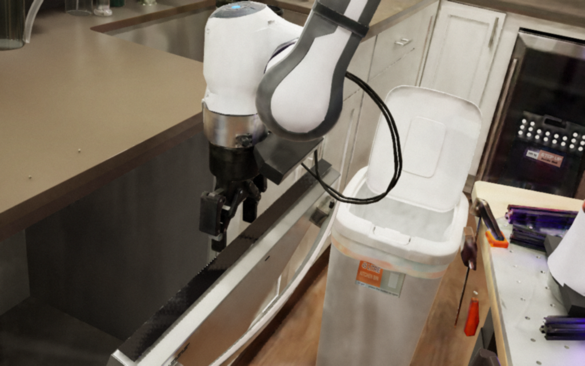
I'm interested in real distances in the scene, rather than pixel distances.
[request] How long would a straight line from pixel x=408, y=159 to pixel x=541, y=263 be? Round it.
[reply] 81 cm
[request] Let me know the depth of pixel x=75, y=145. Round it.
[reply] 89 cm
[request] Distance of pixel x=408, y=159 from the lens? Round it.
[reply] 169 cm
